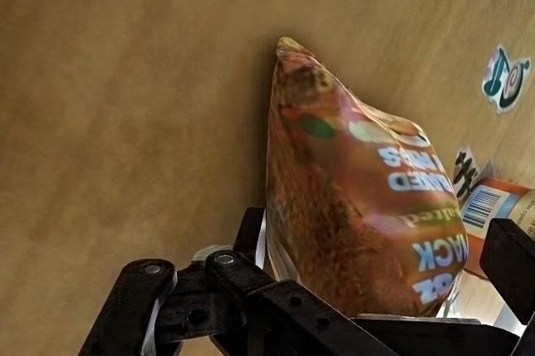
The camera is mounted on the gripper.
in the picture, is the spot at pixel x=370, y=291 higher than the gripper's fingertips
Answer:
No
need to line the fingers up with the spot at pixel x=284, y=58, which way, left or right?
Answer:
Left
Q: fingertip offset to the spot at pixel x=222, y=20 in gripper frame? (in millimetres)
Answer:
Left by 56 mm, up by 74 mm, forward by 5 mm
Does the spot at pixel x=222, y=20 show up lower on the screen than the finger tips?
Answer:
No
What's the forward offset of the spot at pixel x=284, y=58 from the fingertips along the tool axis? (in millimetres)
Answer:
5 mm
